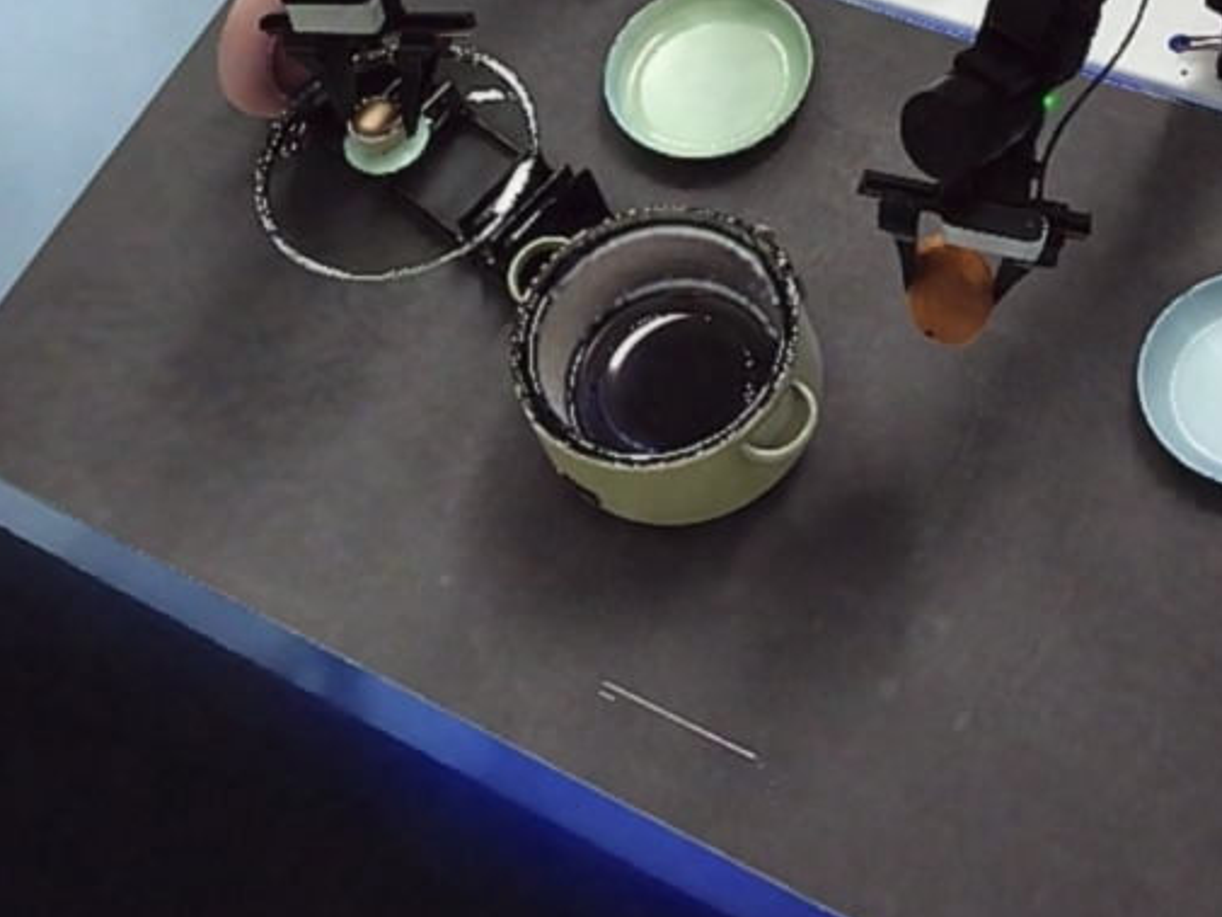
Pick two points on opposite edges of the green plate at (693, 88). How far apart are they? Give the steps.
Real size ≈ 19.6 cm
Opposite edges: (604, 70), (810, 70)
Size in the image = 810 − 604 = 206 px
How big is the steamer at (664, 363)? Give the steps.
Real size ≈ 26.6 cm
Opposite edges: (633, 210), (698, 522)
Size in the image = √((698 − 633)² + (522 − 210)²) = 319 px
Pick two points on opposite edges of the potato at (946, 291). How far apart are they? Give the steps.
Real size ≈ 6.3 cm
Opposite edges: (912, 282), (994, 304)
Size in the image = √((994 − 912)² + (304 − 282)²) = 85 px
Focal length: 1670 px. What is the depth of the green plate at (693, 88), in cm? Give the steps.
Depth = focal length × real size / size in the image = 1670 × 19.6 / 206 = 158.9 cm
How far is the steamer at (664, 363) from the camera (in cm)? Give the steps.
Depth = focal length × real size / size in the image = 1670 × 26.6 / 319 = 139.3 cm
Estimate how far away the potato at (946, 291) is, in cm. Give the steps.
Depth = focal length × real size / size in the image = 1670 × 6.3 / 85 = 123.8 cm
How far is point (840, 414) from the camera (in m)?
1.434
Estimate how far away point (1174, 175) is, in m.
1.461
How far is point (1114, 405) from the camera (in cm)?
139.1
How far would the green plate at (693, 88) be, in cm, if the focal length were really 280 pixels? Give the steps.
Depth = focal length × real size / size in the image = 280 × 19.6 / 206 = 26.6 cm
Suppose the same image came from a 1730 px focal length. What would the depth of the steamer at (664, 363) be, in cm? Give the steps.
Depth = focal length × real size / size in the image = 1730 × 26.6 / 319 = 144.3 cm
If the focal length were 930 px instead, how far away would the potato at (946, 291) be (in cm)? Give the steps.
Depth = focal length × real size / size in the image = 930 × 6.3 / 85 = 68.9 cm
